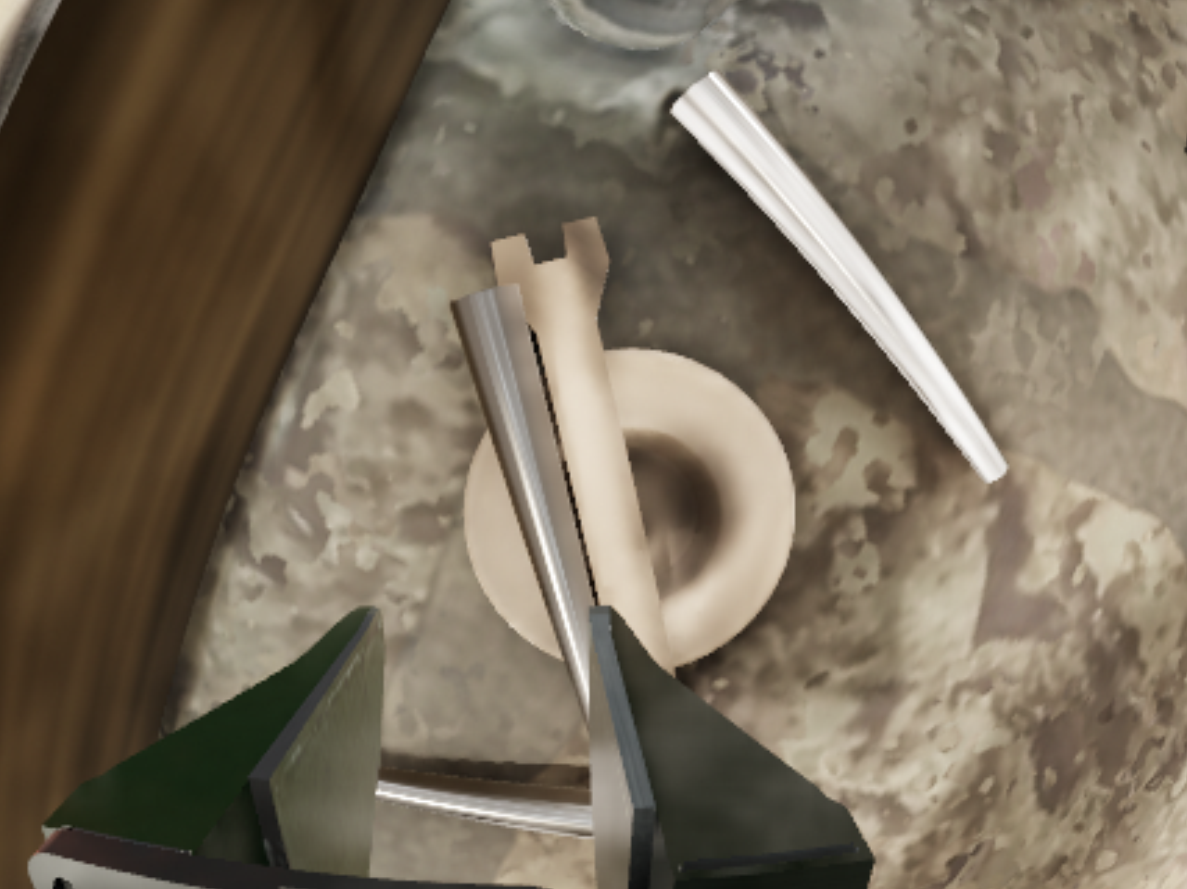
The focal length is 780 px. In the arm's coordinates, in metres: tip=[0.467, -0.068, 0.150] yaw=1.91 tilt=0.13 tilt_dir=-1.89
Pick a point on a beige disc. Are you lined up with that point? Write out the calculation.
Beige disc: at (729, 468)
Going straight down, the gripper lands at: (535, 569)
Offset right in the picture ≈ 0.057 m
Offset up in the picture ≈ 0.030 m
Picture right, in the arm's axes = (cos(yaw), sin(yaw)) = (cos(1.91), sin(1.91)) = (-0.333, 0.943)
Picture up, in the arm's axes = (-sin(yaw), cos(yaw)) = (-0.943, -0.333)
Move = offset right × picture right + offset up × picture up = 0.057 × (-0.333, 0.943) + 0.030 × (-0.943, -0.333) = (-0.047, 0.044) m
Goal = tip + move = (0.467, -0.068) + (-0.047, 0.044) = (0.420, -0.024) m
Distance to move = √((-0.047)² + 0.044²) = 0.064 m
Lined up (within 0.02 m)? 0.064 ≥ 0.02, so no
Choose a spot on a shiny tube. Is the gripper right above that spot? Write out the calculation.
Shiny tube: at (551, 520)
Going straight down, the gripper lands at: (535, 569)
Offset right in the picture ≈ 0.005 m
Offset up in the picture ≈ 0.015 m
Picture right, in the arm's axes = (cos(yaw), sin(yaw)) = (cos(1.91), sin(1.91)) = (-0.333, 0.943)
Picture up, in the arm's axes = (-sin(yaw), cos(yaw)) = (-0.943, -0.333)
Move = offset right × picture right + offset up × picture up = 0.005 × (-0.333, 0.943) + 0.015 × (-0.943, -0.333) = (-0.016, 0.000) m
Goal = tip + move = (0.467, -0.068) + (-0.016, 0.000) = (0.451, -0.068) m
Distance to move = √((-0.016)² + 0.000²) = 0.016 m
Lined up (within 0.02 m)? 0.016 < 0.02, so yes
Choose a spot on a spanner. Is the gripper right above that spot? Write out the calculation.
Spanner: at (596, 448)
Going straight down, the gripper lands at: (535, 569)
Offset right in the picture ≈ 0.017 m
Offset up in the picture ≈ 0.035 m
Picture right, in the arm's axes = (cos(yaw), sin(yaw)) = (cos(1.91), sin(1.91)) = (-0.333, 0.943)
Picture up, in the arm's axes = (-sin(yaw), cos(yaw)) = (-0.943, -0.333)
Move = offset right × picture right + offset up × picture up = 0.017 × (-0.333, 0.943) + 0.035 × (-0.943, -0.333) = (-0.039, 0.004) m
Goal = tip + move = (0.467, -0.068) + (-0.039, 0.004) = (0.428, -0.064) m
Distance to move = √((-0.039)² + 0.004²) = 0.039 m
Lined up (within 0.02 m)? 0.039 ≥ 0.02, so no
